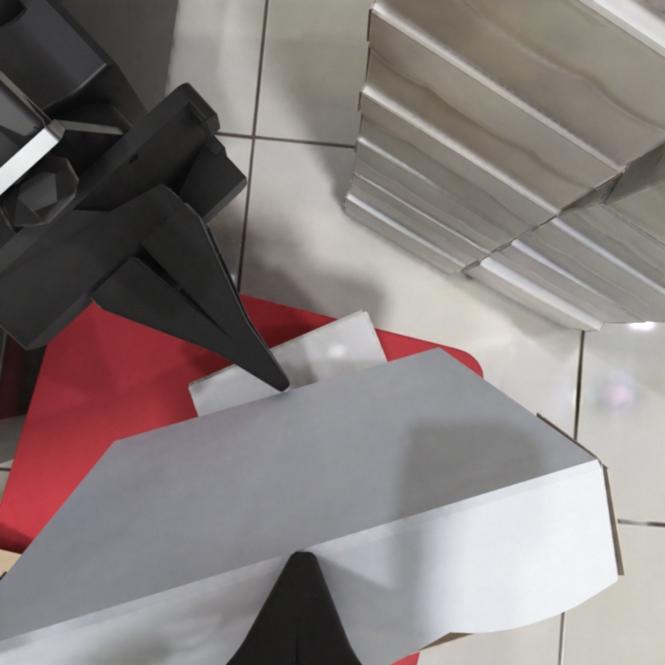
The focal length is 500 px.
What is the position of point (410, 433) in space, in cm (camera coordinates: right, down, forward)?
(2.1, 2.8, 13.8)

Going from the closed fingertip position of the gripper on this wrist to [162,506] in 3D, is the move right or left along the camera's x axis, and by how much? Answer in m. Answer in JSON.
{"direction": "left", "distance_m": 0.040}

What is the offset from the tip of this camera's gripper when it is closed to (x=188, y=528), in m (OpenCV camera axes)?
(-0.029, -0.003, 0.017)

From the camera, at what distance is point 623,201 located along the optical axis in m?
0.287

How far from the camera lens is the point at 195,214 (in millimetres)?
168

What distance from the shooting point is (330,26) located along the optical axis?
587 millimetres

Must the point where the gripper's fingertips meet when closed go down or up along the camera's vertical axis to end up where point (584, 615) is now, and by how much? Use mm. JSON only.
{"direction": "down", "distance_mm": 272}

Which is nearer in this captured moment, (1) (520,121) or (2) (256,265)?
(1) (520,121)

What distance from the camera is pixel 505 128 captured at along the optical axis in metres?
0.256

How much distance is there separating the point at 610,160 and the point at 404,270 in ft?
1.147

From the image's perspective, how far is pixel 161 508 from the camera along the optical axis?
0.441 feet

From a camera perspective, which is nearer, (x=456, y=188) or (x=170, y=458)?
(x=170, y=458)

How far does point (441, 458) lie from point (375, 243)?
1.566ft

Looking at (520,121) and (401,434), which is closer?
(401,434)

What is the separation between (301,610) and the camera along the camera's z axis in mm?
77

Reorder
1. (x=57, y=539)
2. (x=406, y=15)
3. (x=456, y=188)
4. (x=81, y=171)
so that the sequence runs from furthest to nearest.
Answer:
(x=456, y=188), (x=406, y=15), (x=81, y=171), (x=57, y=539)

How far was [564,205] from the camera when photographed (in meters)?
0.290

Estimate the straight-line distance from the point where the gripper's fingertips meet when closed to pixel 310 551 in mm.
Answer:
7

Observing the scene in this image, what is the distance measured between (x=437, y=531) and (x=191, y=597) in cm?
5.1

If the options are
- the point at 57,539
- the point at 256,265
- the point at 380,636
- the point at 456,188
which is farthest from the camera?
the point at 256,265

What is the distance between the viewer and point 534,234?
1.309 feet

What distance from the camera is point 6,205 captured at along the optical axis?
0.350ft

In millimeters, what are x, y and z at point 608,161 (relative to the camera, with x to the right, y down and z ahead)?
(128, -79, 232)

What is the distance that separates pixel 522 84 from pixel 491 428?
0.555 ft

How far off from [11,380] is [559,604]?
0.345 m

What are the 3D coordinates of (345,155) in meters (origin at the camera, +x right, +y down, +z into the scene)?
(0.015, -0.206, 0.581)

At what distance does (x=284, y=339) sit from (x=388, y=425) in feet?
0.697
